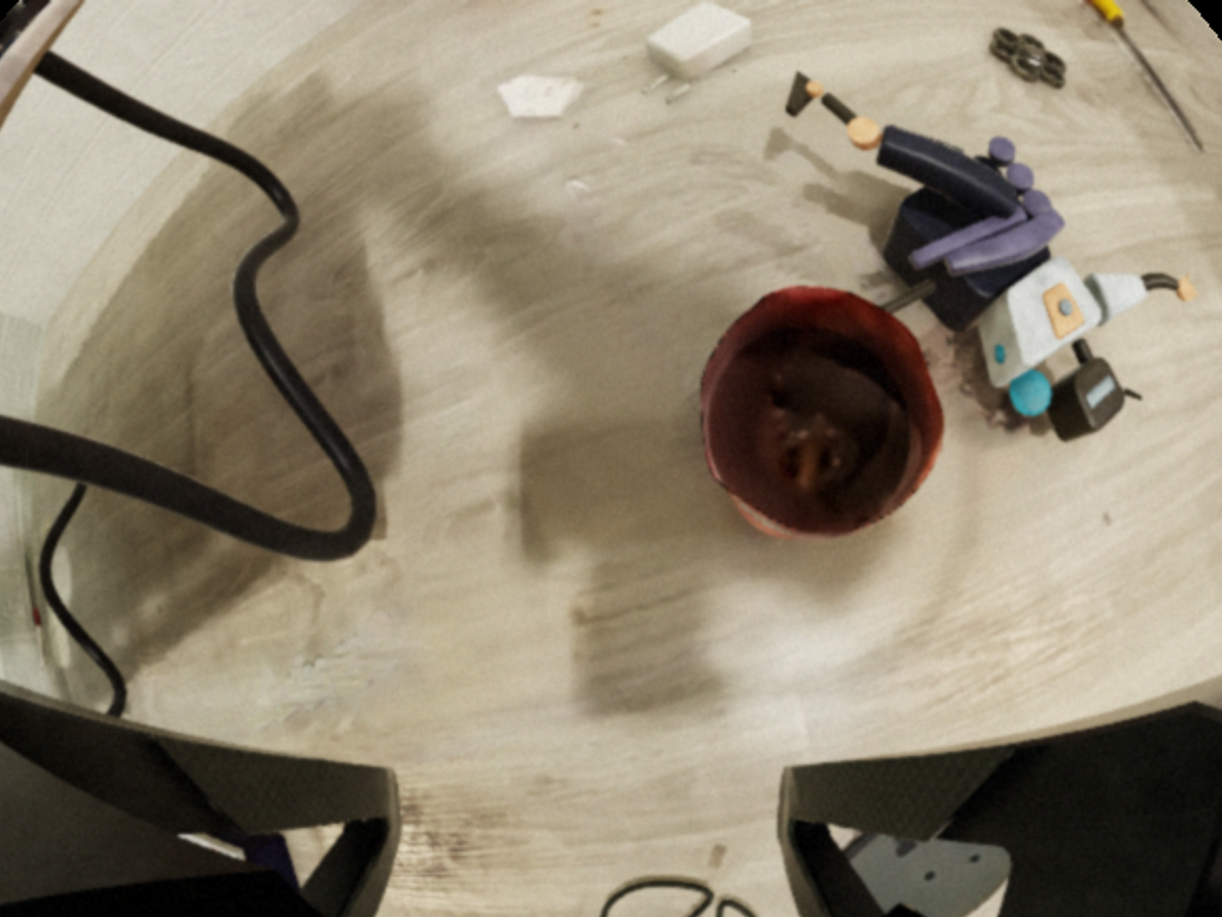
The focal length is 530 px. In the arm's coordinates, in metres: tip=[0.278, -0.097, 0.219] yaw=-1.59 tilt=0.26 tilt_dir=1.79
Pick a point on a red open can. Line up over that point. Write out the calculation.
Red open can: at (860, 426)
Where the gripper would land: (689, 648)
Offset right in the picture ≈ 0.057 m
Offset up in the picture ≈ 0.080 m
Picture right, in the arm's axes = (cos(yaw), sin(yaw)) = (cos(-1.59), sin(-1.59)) = (-0.019, -1.000)
Picture up, in the arm's axes = (-sin(yaw), cos(yaw)) = (1.000, -0.019)
Move = offset right × picture right + offset up × picture up = 0.057 × (-0.019, -1.000) + 0.080 × (1.000, -0.019) = (0.079, -0.059) m
Target = tip + move = (0.278, -0.097) + (0.079, -0.059) = (0.357, -0.156) m
Length of the move = √(0.079² + (-0.059)²) = 0.099 m
Lined up already (within 0.02 m)? 0.099 ≥ 0.02, so no
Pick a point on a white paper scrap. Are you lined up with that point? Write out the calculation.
White paper scrap: at (560, 94)
Where the gripper would land: (689, 648)
Offset right in the picture ≈ -0.070 m
Offset up in the picture ≈ 0.335 m
Picture right, in the arm's axes = (cos(yaw), sin(yaw)) = (cos(-1.59), sin(-1.59)) = (-0.019, -1.000)
Picture up, in the arm's axes = (-sin(yaw), cos(yaw)) = (1.000, -0.019)
Move = offset right × picture right + offset up × picture up = -0.070 × (-0.019, -1.000) + 0.335 × (1.000, -0.019) = (0.336, 0.064) m
Target = tip + move = (0.278, -0.097) + (0.336, 0.064) = (0.614, -0.033) m
Length of the move = √(0.336² + 0.064²) = 0.342 m
Lined up (within 0.02 m)? 0.342 ≥ 0.02, so no
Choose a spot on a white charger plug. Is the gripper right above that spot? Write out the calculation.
White charger plug: at (712, 30)
Where the gripper would land: (689, 648)
Offset right in the picture ≈ 0.033 m
Offset up in the picture ≈ 0.357 m
Picture right, in the arm's axes = (cos(yaw), sin(yaw)) = (cos(-1.59), sin(-1.59)) = (-0.019, -1.000)
Picture up, in the arm's axes = (-sin(yaw), cos(yaw)) = (1.000, -0.019)
Move = offset right × picture right + offset up × picture up = 0.033 × (-0.019, -1.000) + 0.357 × (1.000, -0.019) = (0.356, -0.040) m
Target = tip + move = (0.278, -0.097) + (0.356, -0.040) = (0.634, -0.137) m
Length of the move = √(0.356² + (-0.040)²) = 0.358 m
Lined up (within 0.02 m)? 0.358 ≥ 0.02, so no
